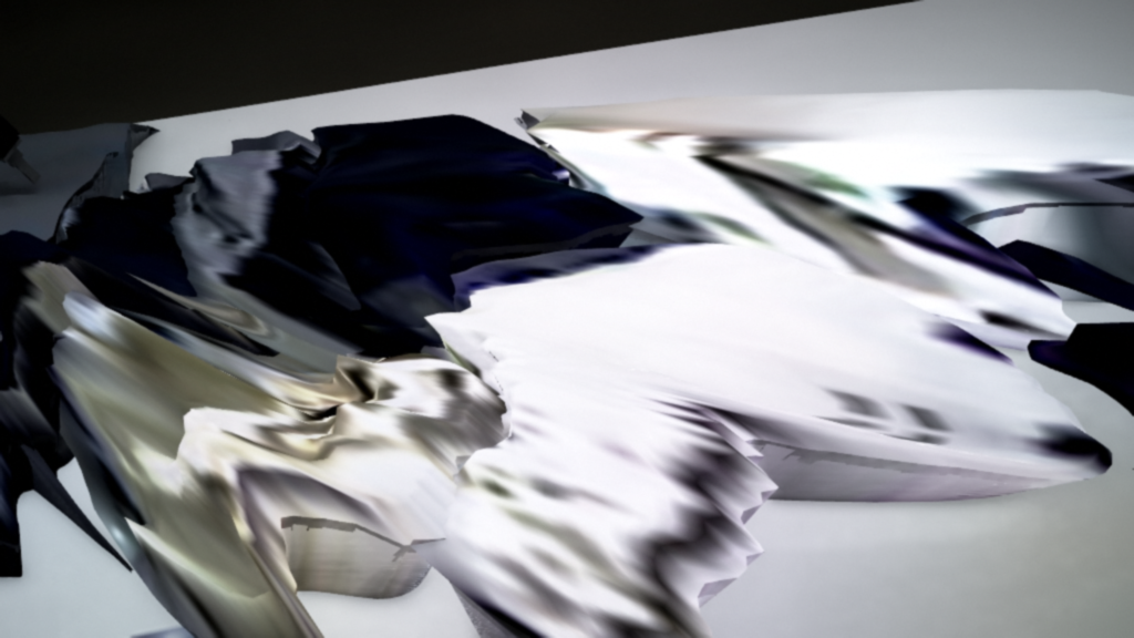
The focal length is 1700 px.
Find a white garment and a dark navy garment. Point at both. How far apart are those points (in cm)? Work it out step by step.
White garment: at (606, 376), depth: about 197.0 cm
Dark navy garment: at (434, 185), depth: about 226.5 cm
Offset across the image: about 32.9 cm
Depth offset = 226.5 - 197.0 = 29.5 cm
Distance = sqrt(offset across the image^2 + depth offset^2) = sqrt(32.9^2 + 29.5^2) = 44.2 cm
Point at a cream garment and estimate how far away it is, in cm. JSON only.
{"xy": [288, 445], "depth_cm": 187.9}
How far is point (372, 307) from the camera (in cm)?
218.0
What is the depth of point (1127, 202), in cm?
217.9
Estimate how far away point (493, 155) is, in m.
2.34
